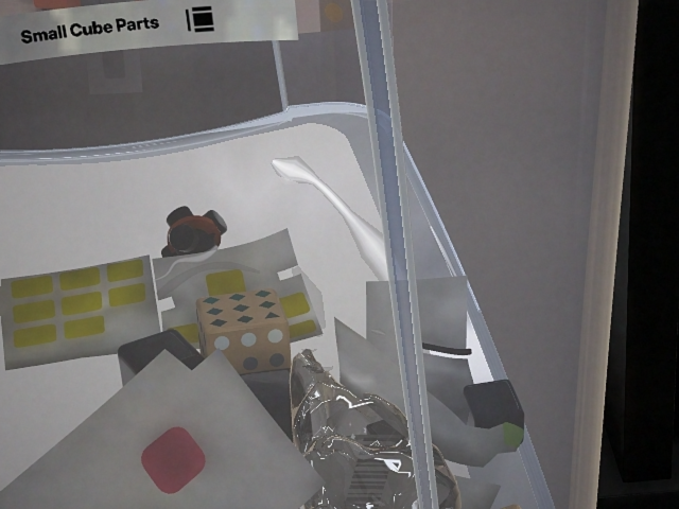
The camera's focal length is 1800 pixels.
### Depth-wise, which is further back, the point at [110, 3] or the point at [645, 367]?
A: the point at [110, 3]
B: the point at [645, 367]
B

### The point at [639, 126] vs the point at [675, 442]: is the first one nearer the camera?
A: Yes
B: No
A

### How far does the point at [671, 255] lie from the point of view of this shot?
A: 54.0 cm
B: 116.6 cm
A

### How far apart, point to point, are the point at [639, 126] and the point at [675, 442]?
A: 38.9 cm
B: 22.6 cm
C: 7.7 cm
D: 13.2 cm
D

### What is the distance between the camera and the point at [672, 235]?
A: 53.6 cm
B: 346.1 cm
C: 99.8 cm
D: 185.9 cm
A

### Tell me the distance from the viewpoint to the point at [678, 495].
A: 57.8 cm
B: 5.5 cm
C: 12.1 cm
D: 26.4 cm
A

